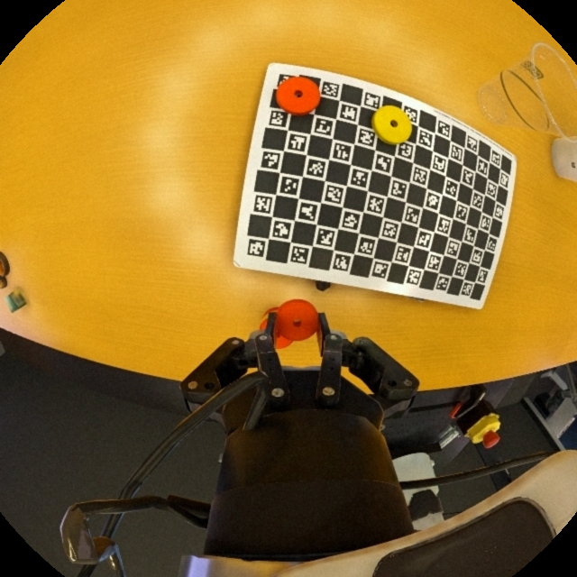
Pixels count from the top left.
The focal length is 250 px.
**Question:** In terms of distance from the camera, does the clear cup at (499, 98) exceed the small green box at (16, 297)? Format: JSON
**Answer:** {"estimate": false}

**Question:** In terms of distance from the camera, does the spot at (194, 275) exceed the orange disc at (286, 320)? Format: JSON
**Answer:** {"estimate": true}

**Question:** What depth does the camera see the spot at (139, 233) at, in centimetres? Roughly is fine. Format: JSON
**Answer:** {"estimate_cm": 24}

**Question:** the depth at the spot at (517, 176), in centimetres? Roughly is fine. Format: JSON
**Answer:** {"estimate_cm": 20}

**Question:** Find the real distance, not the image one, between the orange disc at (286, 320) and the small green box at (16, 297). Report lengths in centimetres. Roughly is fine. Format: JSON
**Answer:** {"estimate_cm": 47}

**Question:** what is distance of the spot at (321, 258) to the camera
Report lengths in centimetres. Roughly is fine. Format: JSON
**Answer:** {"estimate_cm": 23}

